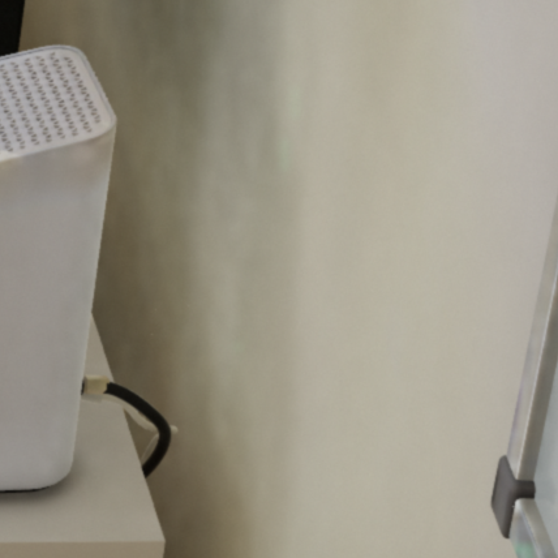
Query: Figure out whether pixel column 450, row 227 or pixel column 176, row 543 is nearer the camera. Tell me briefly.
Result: Pixel column 450, row 227 is closer to the camera.
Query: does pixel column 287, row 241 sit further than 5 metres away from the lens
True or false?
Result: False.
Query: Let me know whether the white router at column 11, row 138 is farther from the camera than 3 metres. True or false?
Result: False.
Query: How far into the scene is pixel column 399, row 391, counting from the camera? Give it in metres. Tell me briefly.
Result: It's roughly 1.82 metres from the lens.
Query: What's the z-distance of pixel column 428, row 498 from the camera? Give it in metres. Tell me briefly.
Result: 1.76 metres or so.
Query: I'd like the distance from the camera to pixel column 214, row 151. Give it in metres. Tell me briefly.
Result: 2.25 metres.
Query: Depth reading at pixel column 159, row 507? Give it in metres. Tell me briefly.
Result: Pixel column 159, row 507 sits about 2.37 metres away.
